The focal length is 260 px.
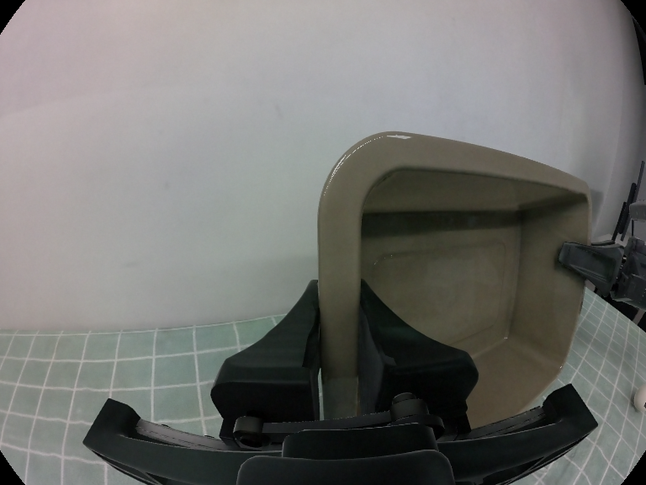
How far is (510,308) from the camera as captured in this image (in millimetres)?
264

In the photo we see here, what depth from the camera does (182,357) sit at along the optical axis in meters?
0.23

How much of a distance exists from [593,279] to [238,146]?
372 millimetres

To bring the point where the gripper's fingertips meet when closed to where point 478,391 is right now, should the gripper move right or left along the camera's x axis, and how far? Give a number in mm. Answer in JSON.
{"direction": "right", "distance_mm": 146}

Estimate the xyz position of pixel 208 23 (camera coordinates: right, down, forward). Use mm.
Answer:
(-98, -185, 156)

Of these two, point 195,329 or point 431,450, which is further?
point 195,329

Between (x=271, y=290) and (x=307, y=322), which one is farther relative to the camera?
(x=271, y=290)

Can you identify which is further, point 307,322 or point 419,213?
point 419,213

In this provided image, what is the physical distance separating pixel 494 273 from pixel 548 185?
13.3 cm

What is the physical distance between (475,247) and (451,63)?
0.23m

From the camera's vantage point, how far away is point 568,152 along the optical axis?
18.15 inches

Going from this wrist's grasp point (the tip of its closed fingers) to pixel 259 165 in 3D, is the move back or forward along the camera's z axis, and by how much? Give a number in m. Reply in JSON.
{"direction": "forward", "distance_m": 0.114}

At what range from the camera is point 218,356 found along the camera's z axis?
24.2 cm

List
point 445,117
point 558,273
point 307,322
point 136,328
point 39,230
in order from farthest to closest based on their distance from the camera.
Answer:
point 445,117 > point 136,328 > point 558,273 > point 39,230 > point 307,322

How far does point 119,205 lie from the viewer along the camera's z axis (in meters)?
0.19

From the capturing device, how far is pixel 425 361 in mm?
51

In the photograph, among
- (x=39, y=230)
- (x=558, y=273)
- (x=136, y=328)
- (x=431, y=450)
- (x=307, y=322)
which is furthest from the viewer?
(x=136, y=328)

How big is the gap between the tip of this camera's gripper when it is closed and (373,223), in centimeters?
8.3

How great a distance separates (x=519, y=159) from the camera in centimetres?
11.5

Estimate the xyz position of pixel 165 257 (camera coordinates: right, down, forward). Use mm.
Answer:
(-159, 15, 234)

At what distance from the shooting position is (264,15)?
0.17 m

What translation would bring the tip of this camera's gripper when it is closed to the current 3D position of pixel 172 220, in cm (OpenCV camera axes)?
(-15.0, -4.5, 10.3)

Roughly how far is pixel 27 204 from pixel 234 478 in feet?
1.04

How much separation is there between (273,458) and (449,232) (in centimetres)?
22.5

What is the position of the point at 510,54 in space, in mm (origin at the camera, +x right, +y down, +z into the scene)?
(299, -301, 271)

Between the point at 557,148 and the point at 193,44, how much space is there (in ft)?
2.36

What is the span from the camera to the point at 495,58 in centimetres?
26.7
